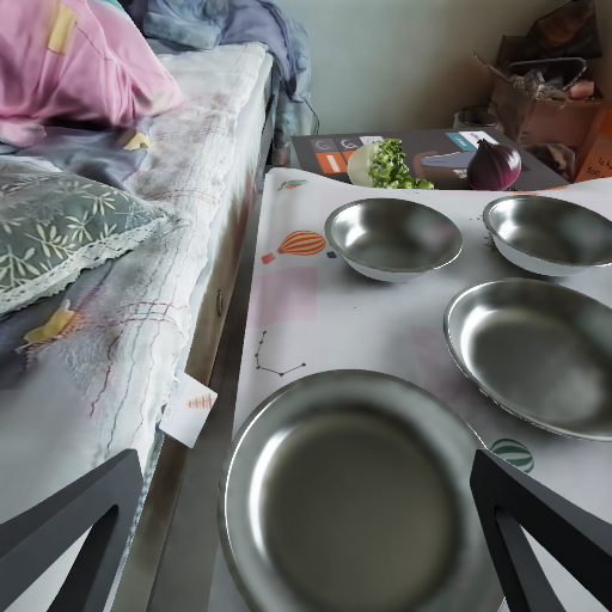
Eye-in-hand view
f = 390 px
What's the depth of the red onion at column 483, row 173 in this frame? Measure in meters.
It's 0.691 m away.
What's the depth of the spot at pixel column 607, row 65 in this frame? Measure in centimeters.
I'd estimate 143.7 cm.
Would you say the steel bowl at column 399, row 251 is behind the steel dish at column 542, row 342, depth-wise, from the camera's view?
yep
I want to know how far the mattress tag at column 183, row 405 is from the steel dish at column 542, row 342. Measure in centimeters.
approx 34.8 cm
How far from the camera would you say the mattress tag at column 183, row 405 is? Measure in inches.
Around 12.6 in.
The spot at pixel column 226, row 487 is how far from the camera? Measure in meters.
Somewhere near 0.253 m.
